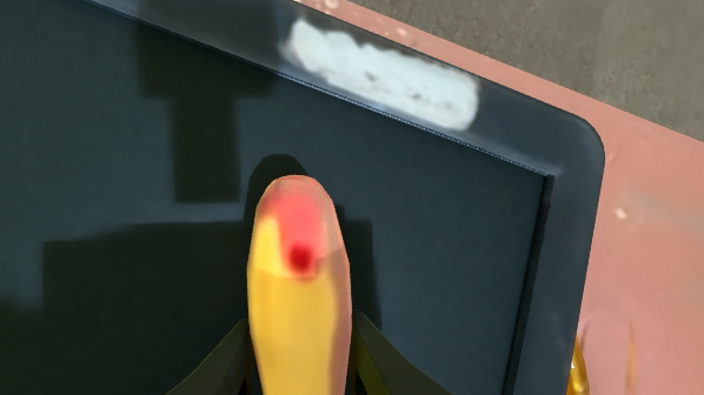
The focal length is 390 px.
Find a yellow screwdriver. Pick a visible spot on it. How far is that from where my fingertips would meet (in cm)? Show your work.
Where the fingertips would meet: pixel (300, 332), depth ≈ 11.0 cm
Yellow screwdriver: pixel (316, 299), depth ≈ 9.3 cm
Ahead = object depth − fingertip depth = 9.3 − 11.0 = -1.7 cm
Right of the fingertips ≈ 0.4 cm
Down from the fingertips ≈ -1.6 cm
Straight-line distance = √(ahead² + right² + down²) = √((-1.7)² + 0.4² + (-1.6)²) = 2.4 cm
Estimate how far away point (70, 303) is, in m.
0.119
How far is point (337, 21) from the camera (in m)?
0.142
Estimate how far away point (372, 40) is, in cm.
14.4
